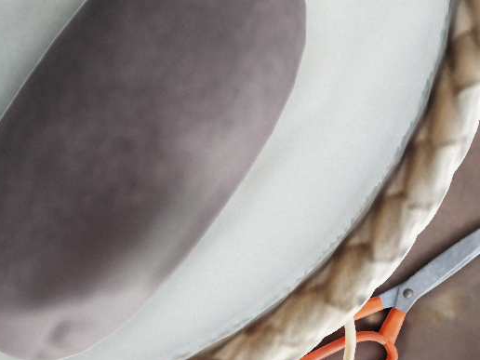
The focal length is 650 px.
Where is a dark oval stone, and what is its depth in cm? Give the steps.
Location: (65, 227)
Endpoints: (19, 88), (215, 218)
Size in pixels = √((215 - 19)² + (218 - 88)²) = 235 px
True size ≈ 5.3 cm
Distance = focal length × true size / size in pixels = 650 × 5.3 / 235 = 14.7 cm
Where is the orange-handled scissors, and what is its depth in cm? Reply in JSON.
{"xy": [436, 273], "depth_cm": 48.4}
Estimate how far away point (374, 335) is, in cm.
48.3
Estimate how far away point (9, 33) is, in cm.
17.0
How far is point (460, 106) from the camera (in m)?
0.169
